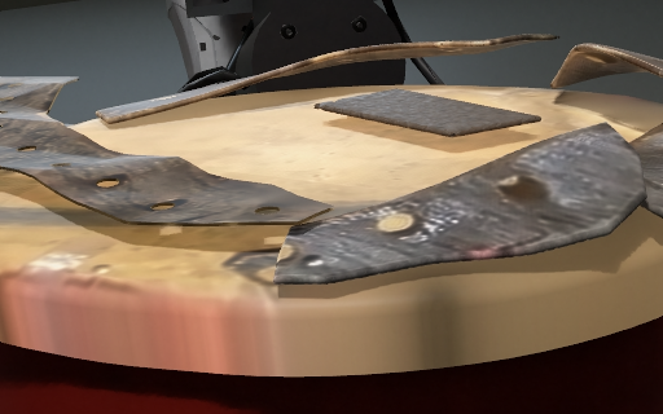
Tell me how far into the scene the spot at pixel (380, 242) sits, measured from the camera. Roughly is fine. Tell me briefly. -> Somewhere near 10 in.
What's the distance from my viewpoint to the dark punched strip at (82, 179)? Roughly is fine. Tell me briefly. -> 12 in.
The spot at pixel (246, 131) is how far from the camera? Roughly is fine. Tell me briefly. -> Somewhere near 15 in.
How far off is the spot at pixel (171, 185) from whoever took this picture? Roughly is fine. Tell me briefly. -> 12 in from the camera.
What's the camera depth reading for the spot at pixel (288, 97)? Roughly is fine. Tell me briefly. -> The depth is 16 in.
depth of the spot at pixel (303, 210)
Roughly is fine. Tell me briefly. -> Around 11 in.
